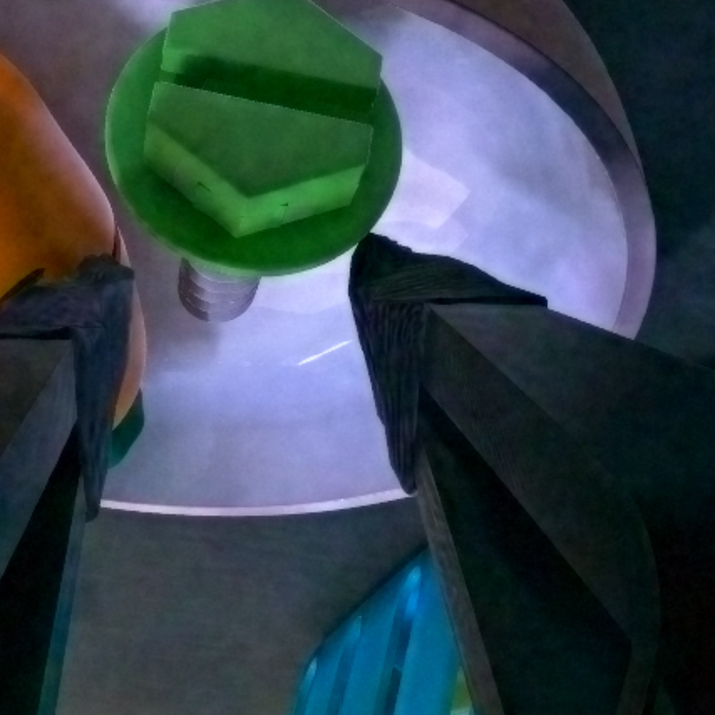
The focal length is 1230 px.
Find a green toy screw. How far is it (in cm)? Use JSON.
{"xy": [262, 94], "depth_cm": 13.5}
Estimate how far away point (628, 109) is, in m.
0.16
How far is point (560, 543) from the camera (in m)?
0.09
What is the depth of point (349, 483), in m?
0.19
